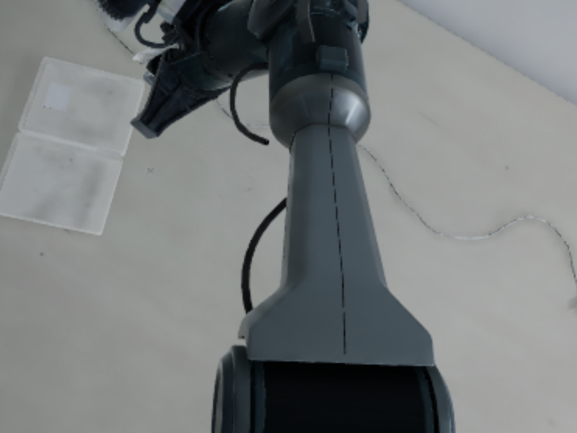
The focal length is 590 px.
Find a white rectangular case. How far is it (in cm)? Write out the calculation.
Location: (90, 109)
Endpoints: (44, 224), (90, 66)
Apparent span = √((90 − 44)² + (224 − 66)²) = 165 px
True span ≈ 18.2 cm
Distance = focal length × true span ÷ apparent span = 590 × 18.2 ÷ 165 = 65.1 cm
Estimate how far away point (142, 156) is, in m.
0.647
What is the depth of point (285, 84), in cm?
31.7
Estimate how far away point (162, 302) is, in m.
0.604
